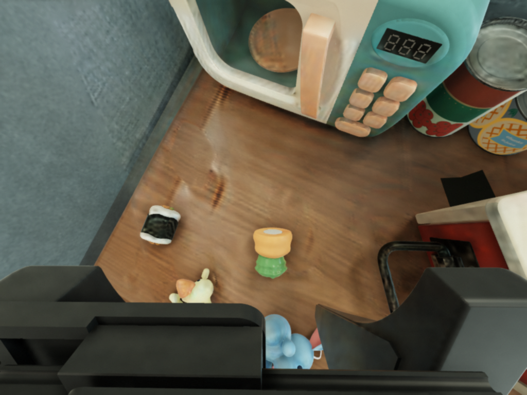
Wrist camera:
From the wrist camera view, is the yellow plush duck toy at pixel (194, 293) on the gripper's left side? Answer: Yep
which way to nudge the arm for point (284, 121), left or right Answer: Right
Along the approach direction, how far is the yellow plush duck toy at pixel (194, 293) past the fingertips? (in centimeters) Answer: 5.1 centimeters
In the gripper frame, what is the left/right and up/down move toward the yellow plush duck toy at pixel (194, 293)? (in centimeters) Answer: Left: 7.0 centimeters, down: 4.1 centimeters
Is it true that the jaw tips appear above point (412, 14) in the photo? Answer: Nope
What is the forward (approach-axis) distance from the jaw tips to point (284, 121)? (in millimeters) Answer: 166 millimeters
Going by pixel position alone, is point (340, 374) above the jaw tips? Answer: Nope
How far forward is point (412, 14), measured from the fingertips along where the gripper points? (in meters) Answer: 0.034 meters
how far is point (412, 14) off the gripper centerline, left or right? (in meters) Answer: Right: 0.076 meters
